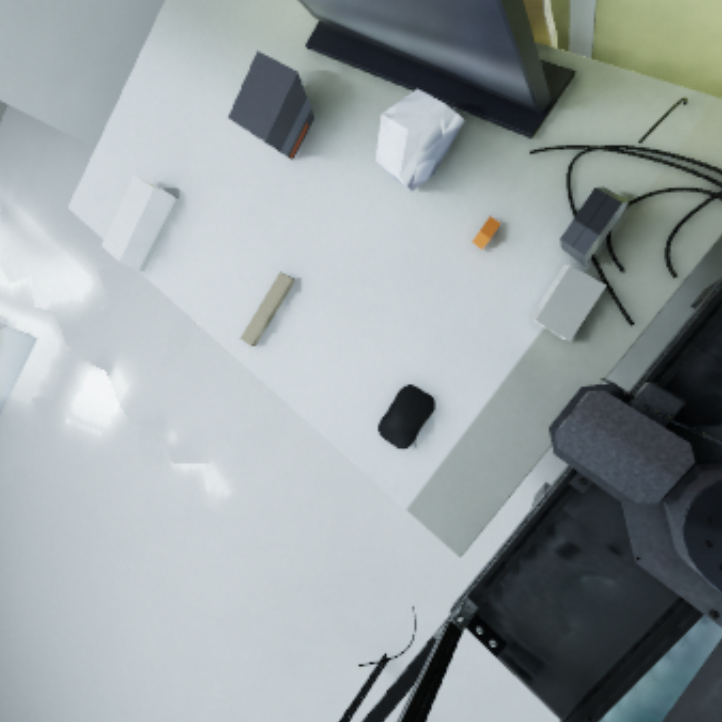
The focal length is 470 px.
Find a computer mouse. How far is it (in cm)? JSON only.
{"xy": [406, 404], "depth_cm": 70.5}
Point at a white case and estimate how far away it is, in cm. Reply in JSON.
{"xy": [144, 233], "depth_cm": 98.3}
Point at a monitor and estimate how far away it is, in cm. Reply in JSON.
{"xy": [391, 18], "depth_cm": 63.0}
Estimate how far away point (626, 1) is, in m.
0.563
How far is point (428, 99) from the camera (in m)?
0.656
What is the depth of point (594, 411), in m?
0.527
